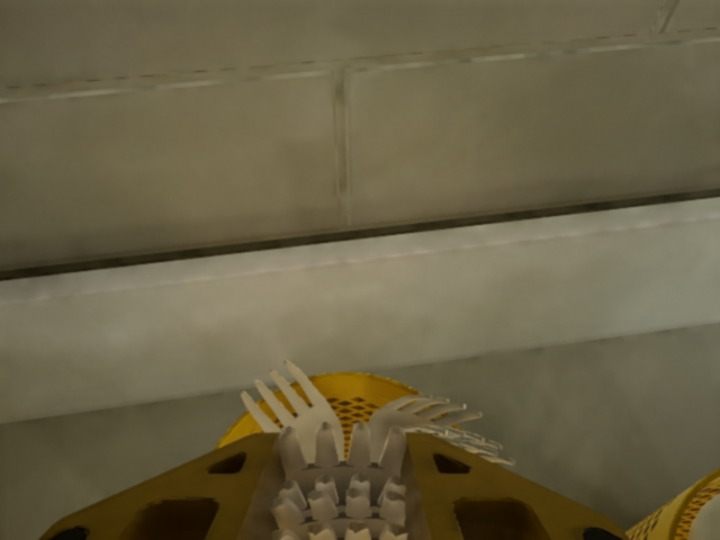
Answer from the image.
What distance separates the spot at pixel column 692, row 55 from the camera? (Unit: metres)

Its depth is about 0.179 metres.

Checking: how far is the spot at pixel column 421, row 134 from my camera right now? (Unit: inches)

Estimated at 7.4 inches.

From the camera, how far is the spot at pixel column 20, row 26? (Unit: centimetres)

It's roughly 13.8 centimetres from the lens.

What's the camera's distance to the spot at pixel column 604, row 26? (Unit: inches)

It's about 6.5 inches away.

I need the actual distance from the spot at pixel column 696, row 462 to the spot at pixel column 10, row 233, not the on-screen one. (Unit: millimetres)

It comes to 337 millimetres.

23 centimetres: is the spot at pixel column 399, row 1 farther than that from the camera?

No

